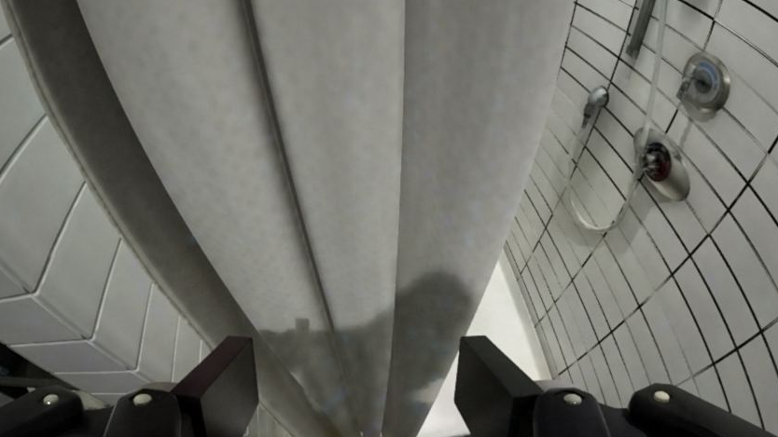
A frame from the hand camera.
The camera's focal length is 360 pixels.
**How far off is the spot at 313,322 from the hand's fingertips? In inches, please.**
5.5

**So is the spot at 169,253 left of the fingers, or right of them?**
left

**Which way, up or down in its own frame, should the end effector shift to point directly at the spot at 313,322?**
down

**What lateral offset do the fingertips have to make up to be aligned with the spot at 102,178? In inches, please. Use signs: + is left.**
+4.6

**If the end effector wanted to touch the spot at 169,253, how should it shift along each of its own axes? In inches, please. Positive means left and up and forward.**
+4.5, +0.8, +4.0

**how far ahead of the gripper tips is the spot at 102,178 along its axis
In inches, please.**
1.6

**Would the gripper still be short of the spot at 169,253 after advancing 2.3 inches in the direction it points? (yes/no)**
yes

